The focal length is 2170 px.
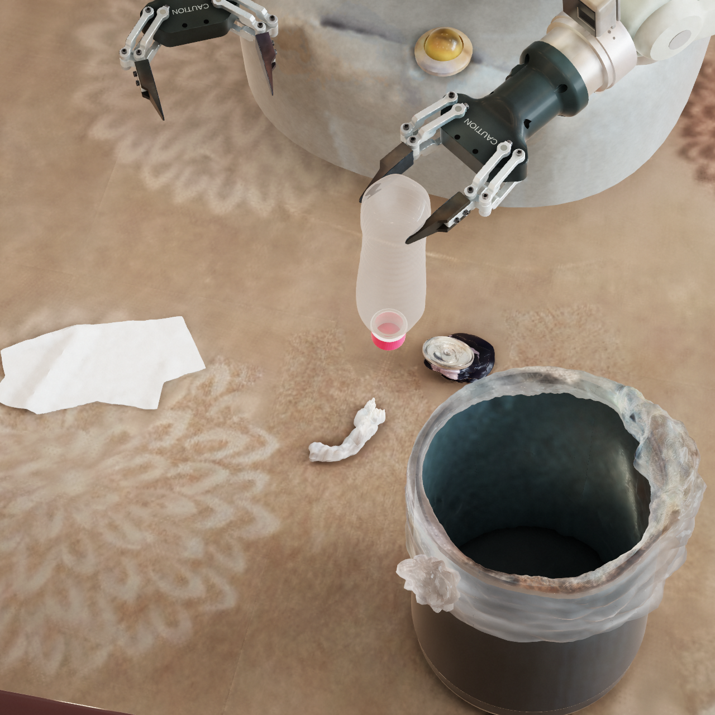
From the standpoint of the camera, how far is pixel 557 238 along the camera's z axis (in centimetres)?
242.5

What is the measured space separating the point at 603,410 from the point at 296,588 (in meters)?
0.385

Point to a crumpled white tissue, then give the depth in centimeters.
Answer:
(319,450), 226.0 centimeters

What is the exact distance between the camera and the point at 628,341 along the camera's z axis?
2.345 meters

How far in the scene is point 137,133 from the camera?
8.272 feet

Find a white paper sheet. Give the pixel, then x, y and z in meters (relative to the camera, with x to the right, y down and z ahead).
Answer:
(91, 356), at (-0.287, -0.002, 2.344)

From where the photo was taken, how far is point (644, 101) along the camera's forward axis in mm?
2278

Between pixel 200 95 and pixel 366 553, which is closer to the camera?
pixel 366 553

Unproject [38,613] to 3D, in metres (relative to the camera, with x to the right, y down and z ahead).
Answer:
(-0.319, 0.256, 2.173)

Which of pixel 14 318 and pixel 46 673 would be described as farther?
pixel 14 318

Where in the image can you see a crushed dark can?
(456, 364)

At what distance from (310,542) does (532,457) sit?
25.9 centimetres

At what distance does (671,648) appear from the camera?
2138 millimetres

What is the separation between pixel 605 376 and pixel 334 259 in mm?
332

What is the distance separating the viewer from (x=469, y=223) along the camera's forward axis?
2439 millimetres

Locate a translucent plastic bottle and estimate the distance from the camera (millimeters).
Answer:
[379,277], 1789 millimeters

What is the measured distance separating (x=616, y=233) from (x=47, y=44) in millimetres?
724

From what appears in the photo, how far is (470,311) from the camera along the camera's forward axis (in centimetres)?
237.1

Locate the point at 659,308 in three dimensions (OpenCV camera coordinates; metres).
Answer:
(0.330, -0.053, 2.368)

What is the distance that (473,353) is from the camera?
2.310 meters

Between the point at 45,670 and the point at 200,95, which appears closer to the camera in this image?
the point at 45,670
